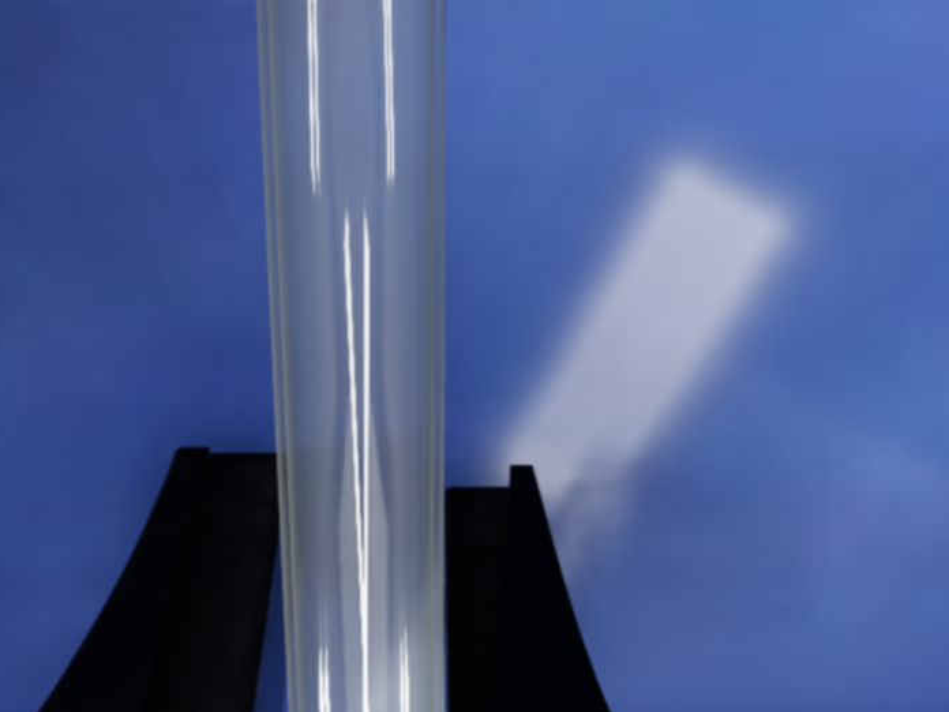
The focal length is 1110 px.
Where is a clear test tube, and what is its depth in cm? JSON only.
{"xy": [367, 182], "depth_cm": 10.6}
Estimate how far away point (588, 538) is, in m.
0.158
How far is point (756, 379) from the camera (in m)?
0.151
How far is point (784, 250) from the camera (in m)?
0.145
